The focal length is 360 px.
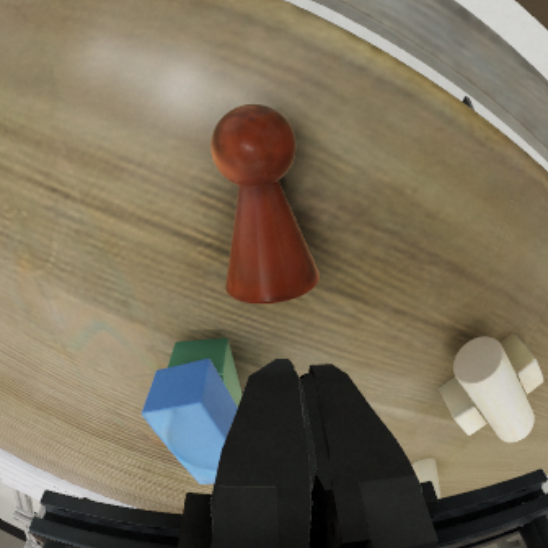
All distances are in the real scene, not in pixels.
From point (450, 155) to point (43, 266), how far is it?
0.702ft

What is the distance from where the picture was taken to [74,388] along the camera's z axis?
21.0cm

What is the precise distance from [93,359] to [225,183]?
135 millimetres

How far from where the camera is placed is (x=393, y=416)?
8.86 inches

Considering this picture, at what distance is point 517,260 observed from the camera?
0.570 feet

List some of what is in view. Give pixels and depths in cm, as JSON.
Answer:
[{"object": "red pawn", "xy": [253, 165], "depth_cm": 11.9}, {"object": "plain cylinder", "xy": [473, 367], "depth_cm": 16.5}]

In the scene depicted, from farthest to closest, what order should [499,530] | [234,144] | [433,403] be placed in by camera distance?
1. [433,403]
2. [234,144]
3. [499,530]

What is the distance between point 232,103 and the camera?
13.7 cm

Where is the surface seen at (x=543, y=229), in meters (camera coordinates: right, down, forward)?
(0.154, -0.023, 0.166)

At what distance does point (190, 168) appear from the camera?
149 mm

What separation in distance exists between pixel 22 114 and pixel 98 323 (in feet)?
0.39

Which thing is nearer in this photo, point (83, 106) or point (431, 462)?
point (83, 106)

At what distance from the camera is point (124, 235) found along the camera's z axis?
6.39 inches

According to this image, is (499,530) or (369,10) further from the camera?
(369,10)

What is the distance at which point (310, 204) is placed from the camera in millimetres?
158

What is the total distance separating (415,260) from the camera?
0.564 ft

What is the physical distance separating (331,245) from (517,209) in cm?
10.4

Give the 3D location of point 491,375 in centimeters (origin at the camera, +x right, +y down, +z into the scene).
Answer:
(10.8, 5.2, 15.3)
